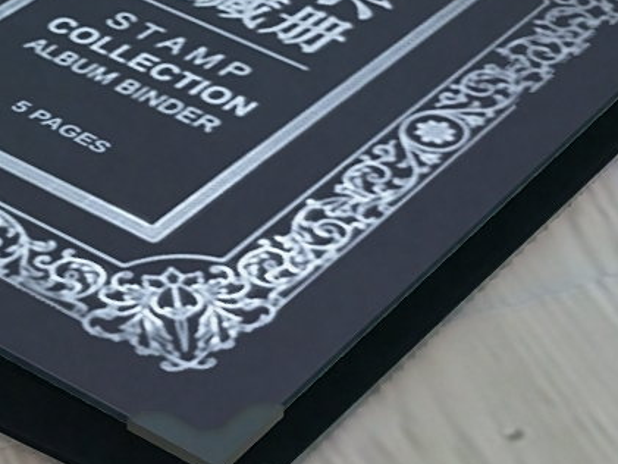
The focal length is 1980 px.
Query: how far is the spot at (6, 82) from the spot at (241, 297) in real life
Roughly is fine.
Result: 13 cm.
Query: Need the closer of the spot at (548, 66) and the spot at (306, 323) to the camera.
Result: The spot at (306, 323).
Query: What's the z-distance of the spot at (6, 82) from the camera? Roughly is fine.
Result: 62 cm.
